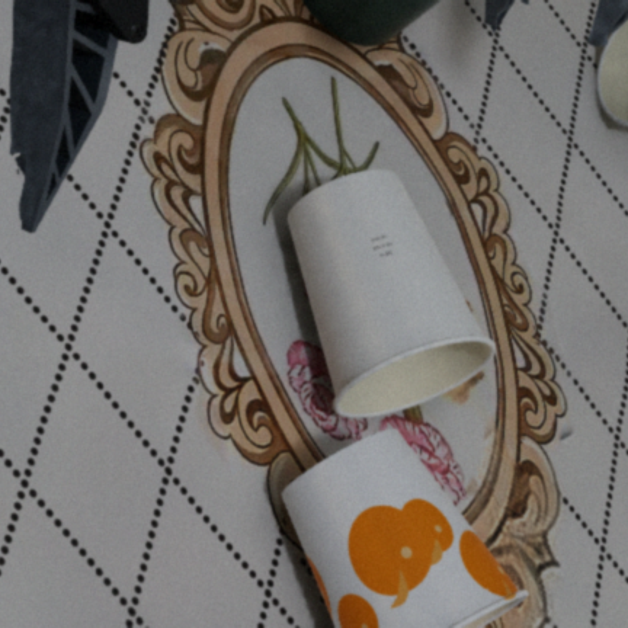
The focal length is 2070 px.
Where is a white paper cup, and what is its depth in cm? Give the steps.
Pixel: (348, 231)
Opposite edges: (364, 171), (420, 403)
Size in pixels = sqrt((420 - 364)^2 + (403 - 171)^2) = 239 px
Real size: about 10.7 cm
Distance = focal length * real size / size in pixels = 2070 * 10.7 / 239 = 92.7 cm
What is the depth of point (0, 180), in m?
0.824
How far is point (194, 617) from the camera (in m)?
0.804
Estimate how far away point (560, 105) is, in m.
1.078
